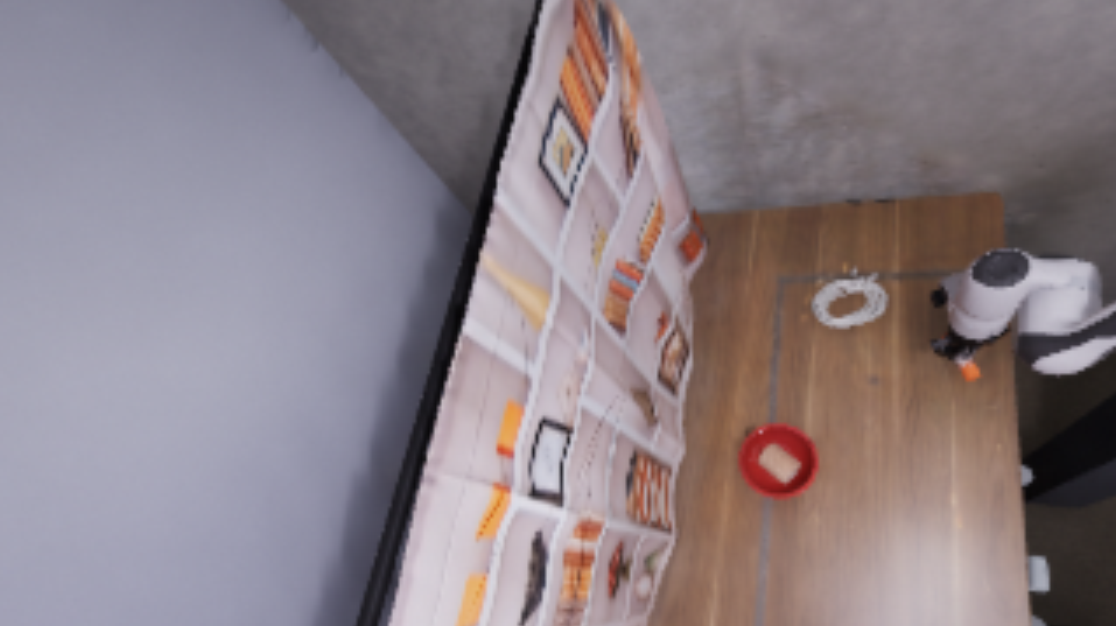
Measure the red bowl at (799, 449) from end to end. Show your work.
Actual size ≈ 17.2 cm
Endpoints: (738, 461), (818, 461)
Size in the image = 818 - 738 = 80 px
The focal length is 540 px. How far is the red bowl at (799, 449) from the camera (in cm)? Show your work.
Distance = focal length · actual size / size in the image = 540 · 17.2 / 80 = 116.1 cm
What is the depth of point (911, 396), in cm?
118.4
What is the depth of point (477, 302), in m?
0.585
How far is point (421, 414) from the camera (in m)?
0.620
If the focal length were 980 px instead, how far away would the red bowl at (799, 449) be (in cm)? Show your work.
Distance = focal length · actual size / size in the image = 980 · 17.2 / 80 = 210.7 cm
